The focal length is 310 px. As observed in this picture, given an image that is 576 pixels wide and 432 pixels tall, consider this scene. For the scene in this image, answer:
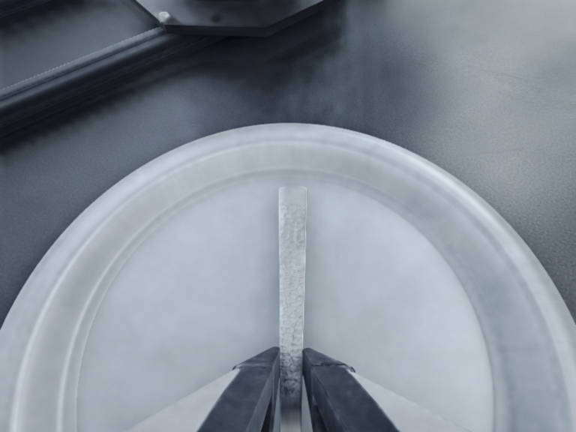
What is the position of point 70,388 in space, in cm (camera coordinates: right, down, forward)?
(-10.0, 8.0, 14.3)

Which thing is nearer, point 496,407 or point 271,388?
point 271,388

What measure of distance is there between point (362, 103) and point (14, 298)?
0.26 m

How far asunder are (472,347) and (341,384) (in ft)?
0.32

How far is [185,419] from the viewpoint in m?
0.07

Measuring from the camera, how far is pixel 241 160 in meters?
0.20

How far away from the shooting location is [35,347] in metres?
0.14

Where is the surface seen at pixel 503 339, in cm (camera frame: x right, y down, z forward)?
(10.3, 5.9, 14.7)

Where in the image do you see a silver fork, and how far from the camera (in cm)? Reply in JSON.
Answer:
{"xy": [287, 312], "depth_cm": 13.6}

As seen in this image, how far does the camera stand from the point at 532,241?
17.7 centimetres

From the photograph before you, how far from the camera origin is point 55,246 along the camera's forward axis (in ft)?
0.54

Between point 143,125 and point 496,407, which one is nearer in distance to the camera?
point 496,407

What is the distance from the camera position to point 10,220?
0.634ft

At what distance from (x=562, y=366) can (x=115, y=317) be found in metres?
0.21

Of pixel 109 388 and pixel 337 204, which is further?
pixel 337 204

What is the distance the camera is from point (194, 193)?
197 millimetres

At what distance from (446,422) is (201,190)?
17.1 cm

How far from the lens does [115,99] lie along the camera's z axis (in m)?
0.25
